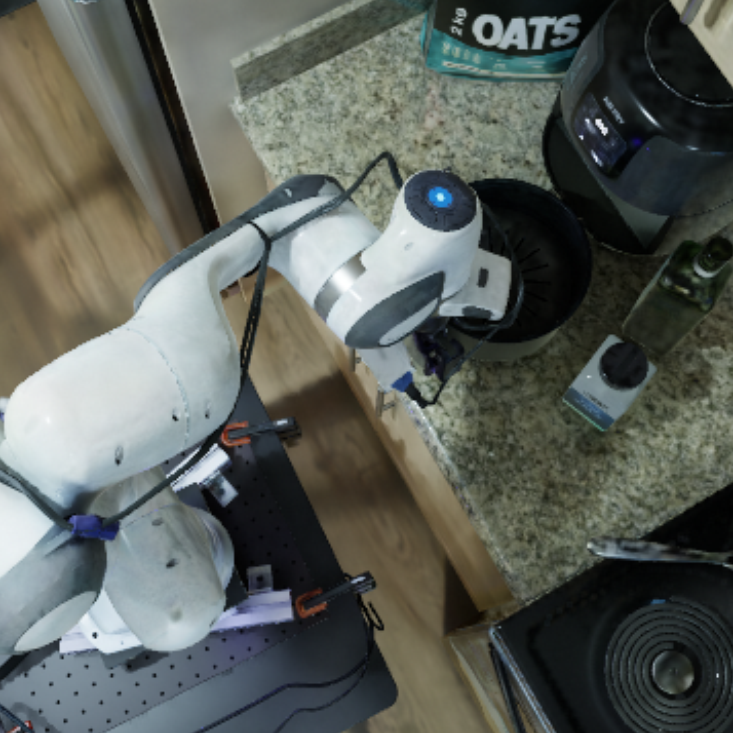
<question>Tell me the distance between the dark green glass bottle located at 653,329 and the spot at 317,130.</question>
<answer>~55 cm</answer>
<question>Tell me the distance between the spot at 701,596 and the spot at 66,374.</question>
<answer>~91 cm</answer>
<question>Tell me the distance between the spot at 707,364 and the spot at 541,134.</question>
<answer>~40 cm</answer>
<question>Tell me the distance between the spot at 415,477 and the spot at 448,294.</question>
<answer>~102 cm</answer>
